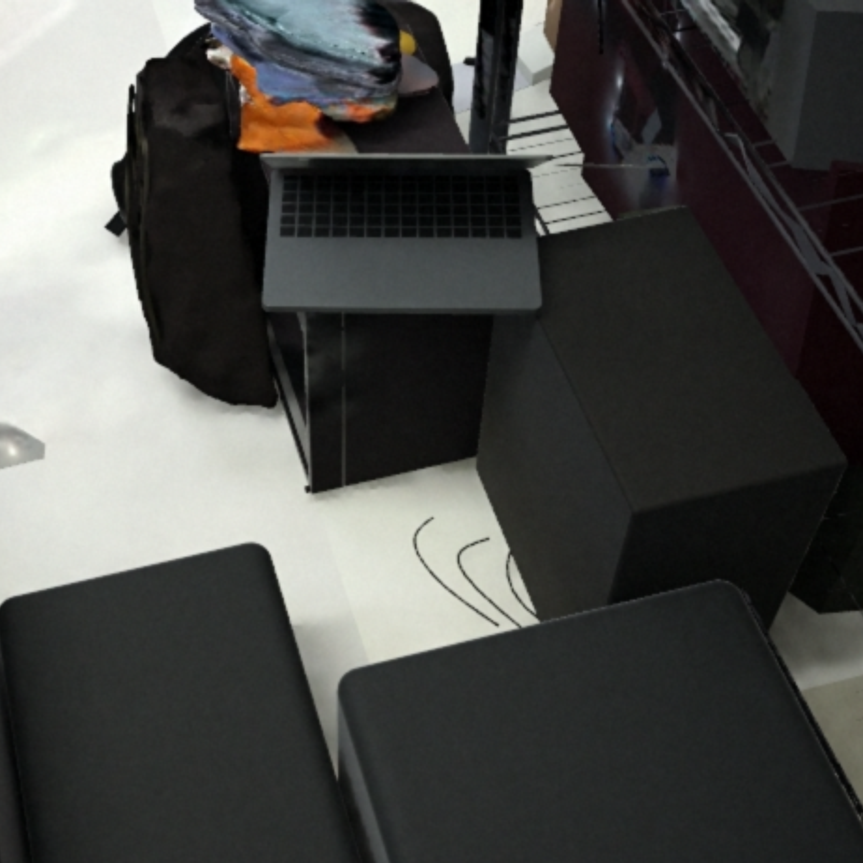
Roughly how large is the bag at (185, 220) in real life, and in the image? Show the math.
True span ≈ 46.9 cm
Opposite edges: (156, 58), (218, 399)
Apparent span = sqrt((218 - 156)^2 + (399 - 58)^2) = 347 px
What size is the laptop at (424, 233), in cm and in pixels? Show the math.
True span ≈ 30.4 cm
Opposite edges: (267, 232), (535, 235)
Apparent span = sqrt((535 - 267)^2 + (235 - 232)^2) = 268 px
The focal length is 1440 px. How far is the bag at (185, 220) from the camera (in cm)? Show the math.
Distance = focal length * true span / apparent span = 1440 * 46.9 / 347 = 194.6 cm
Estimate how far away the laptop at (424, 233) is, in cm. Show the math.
Distance = focal length * true span / apparent span = 1440 * 30.4 / 268 = 163.3 cm
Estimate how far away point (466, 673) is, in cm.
144.2
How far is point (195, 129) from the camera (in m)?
1.868
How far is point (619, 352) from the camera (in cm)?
153.2
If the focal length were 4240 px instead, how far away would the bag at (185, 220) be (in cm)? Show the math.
Distance = focal length * true span / apparent span = 4240 * 46.9 / 347 = 573.1 cm
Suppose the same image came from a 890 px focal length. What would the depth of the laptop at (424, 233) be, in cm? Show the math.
Distance = focal length * true span / apparent span = 890 * 30.4 / 268 = 101.0 cm
